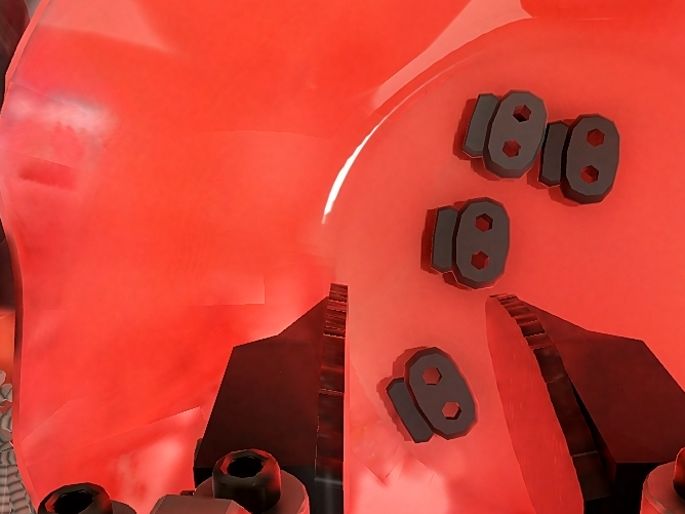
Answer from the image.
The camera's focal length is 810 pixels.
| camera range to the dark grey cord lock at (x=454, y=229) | 7.6 inches |
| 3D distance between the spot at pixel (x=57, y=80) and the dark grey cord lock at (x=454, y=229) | 3.7 inches |
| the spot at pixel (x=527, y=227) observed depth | 7.8 inches |
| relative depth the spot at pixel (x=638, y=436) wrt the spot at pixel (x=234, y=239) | -4.2 inches |
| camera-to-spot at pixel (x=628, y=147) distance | 7.8 inches |
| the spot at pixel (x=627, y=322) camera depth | 7.7 inches |
